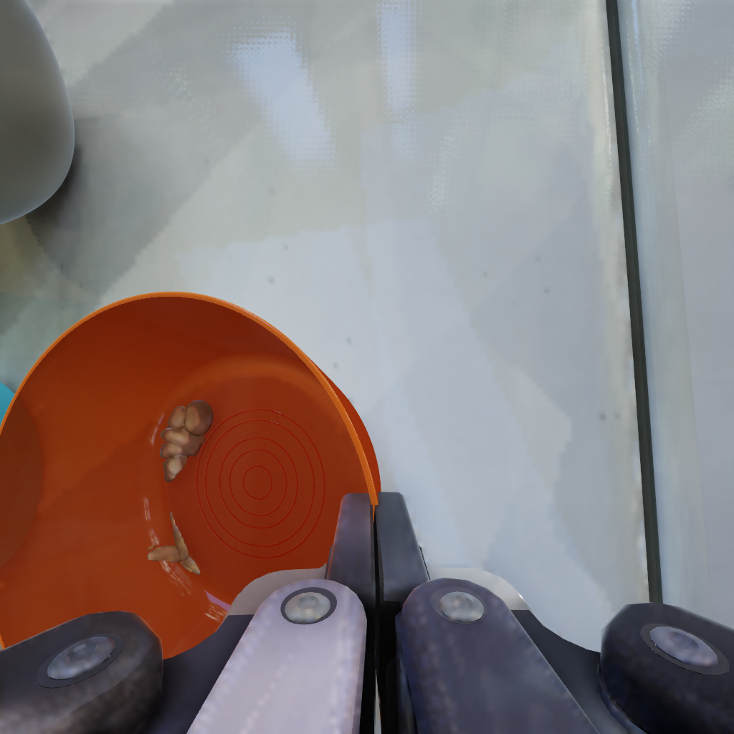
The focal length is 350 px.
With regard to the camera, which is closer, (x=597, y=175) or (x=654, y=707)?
(x=654, y=707)

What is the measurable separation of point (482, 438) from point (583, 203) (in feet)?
0.28

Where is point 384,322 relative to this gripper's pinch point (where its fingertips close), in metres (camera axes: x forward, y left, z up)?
(0.046, -0.005, 0.055)

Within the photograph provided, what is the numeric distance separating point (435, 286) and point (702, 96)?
0.329 ft

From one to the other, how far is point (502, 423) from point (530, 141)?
0.10 meters

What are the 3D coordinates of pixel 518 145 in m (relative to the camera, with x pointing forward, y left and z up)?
(0.122, -0.053, 0.077)

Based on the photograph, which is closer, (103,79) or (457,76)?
(457,76)

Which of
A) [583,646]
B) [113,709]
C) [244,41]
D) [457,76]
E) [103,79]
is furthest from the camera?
[103,79]

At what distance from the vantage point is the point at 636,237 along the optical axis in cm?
11.6

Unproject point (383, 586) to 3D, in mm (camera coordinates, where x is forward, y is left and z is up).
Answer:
(45, -2, -28)

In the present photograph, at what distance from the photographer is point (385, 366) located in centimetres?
12.5

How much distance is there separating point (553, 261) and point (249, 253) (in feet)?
0.37

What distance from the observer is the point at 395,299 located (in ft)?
0.41

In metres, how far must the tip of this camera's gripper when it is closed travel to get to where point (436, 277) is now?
0.09

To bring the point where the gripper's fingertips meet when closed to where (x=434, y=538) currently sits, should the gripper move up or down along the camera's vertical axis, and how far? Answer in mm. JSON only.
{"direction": "down", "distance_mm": 18}

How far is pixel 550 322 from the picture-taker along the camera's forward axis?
11.5 centimetres

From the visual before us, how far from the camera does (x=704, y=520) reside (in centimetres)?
10.1

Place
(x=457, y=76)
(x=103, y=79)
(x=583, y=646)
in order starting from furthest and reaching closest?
(x=103, y=79)
(x=457, y=76)
(x=583, y=646)

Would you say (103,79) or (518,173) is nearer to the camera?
(518,173)

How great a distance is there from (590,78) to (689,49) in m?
0.03

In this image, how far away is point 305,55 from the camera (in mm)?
145

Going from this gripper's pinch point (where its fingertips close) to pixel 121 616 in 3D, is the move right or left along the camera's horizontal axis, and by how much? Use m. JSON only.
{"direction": "left", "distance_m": 0.026}

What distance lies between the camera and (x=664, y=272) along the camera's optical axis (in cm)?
11.0

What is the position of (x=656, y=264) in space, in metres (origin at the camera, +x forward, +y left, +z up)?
(0.111, -0.091, 0.032)

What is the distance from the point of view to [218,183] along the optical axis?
0.15 m

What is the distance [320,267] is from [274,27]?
111 millimetres

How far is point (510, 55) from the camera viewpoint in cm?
12.6
